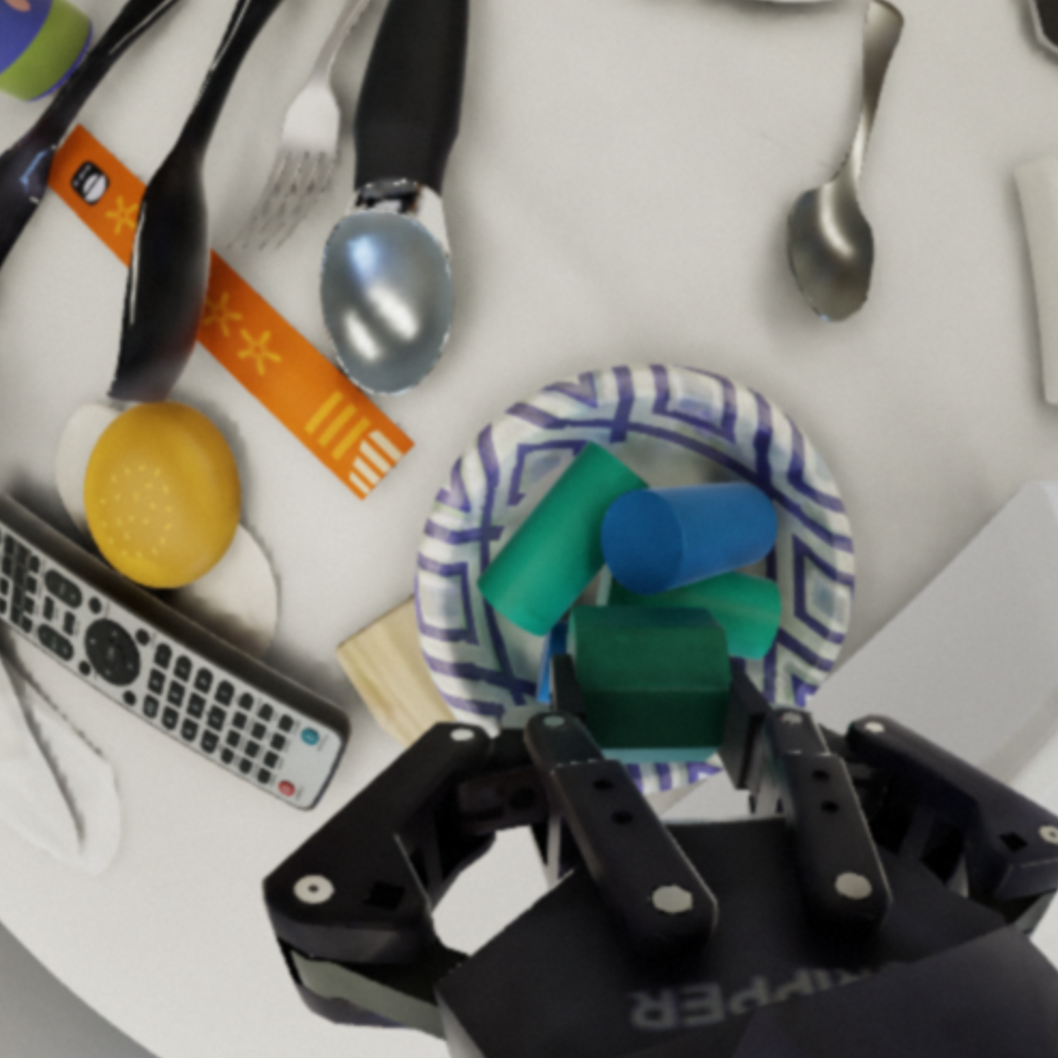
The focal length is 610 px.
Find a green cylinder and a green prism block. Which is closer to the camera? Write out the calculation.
Green cylinder: pixel (563, 550), depth: about 18.3 cm
Green prism block: pixel (625, 666), depth: about 14.9 cm
Compare the depths: 14.9 < 18.3
Answer: green prism block
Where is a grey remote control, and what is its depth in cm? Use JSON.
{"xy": [215, 681], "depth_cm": 20.4}
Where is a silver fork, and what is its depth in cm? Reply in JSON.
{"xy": [320, 116], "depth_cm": 15.3}
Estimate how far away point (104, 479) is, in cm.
17.6
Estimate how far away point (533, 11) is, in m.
0.148
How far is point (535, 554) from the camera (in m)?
0.184
